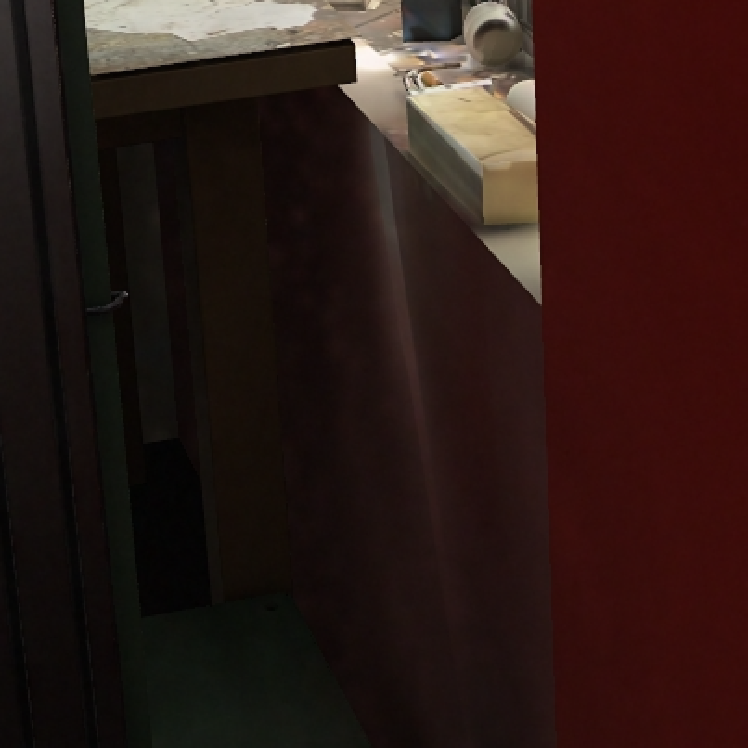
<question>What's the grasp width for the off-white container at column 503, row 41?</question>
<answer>0.04 m.</answer>
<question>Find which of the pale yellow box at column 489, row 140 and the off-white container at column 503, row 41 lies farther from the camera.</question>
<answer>The off-white container.</answer>
